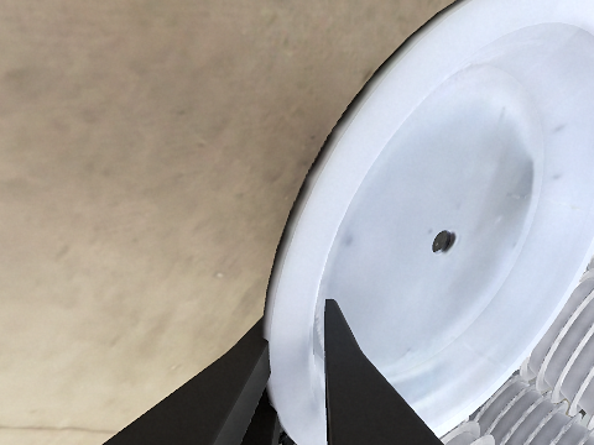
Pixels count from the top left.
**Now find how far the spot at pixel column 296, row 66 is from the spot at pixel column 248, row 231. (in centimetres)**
7.9 centimeters

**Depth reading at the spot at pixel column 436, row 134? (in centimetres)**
10.9 centimeters

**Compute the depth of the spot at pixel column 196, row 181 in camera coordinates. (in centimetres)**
14.1 centimeters

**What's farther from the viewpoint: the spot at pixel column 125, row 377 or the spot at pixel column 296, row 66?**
The spot at pixel column 125, row 377

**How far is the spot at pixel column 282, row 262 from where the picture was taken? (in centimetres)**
6.7 centimeters

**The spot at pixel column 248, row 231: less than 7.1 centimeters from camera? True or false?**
False

